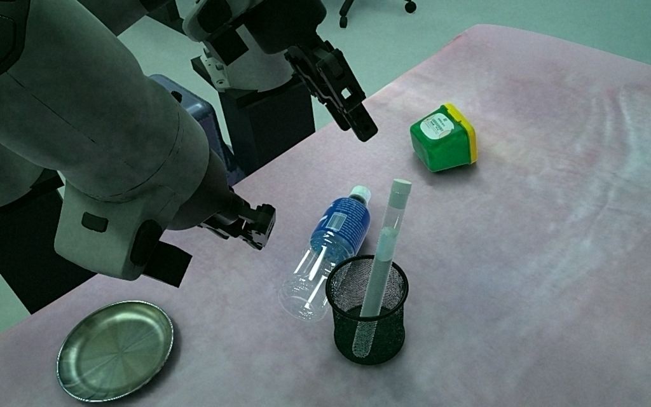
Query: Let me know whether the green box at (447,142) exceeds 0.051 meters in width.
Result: yep
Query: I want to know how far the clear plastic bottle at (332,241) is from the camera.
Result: 0.701 meters
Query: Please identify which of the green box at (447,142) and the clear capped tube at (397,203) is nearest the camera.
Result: the clear capped tube
